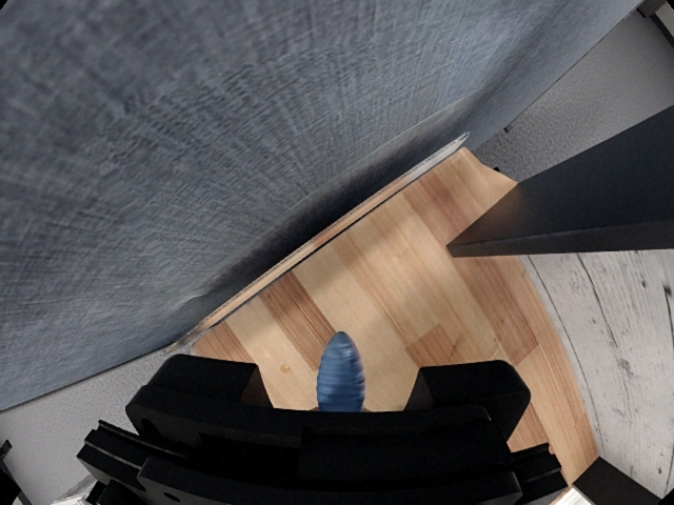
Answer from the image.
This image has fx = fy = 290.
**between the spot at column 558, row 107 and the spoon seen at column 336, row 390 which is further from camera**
The spot at column 558, row 107.

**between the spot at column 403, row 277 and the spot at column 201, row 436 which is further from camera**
The spot at column 403, row 277.

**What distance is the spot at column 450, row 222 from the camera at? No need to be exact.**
Approximately 19 cm.

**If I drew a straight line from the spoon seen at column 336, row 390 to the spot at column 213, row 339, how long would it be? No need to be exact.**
Approximately 11 cm.

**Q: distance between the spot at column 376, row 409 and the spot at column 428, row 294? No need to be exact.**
Approximately 9 cm.

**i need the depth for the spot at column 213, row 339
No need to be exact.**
Approximately 19 cm.

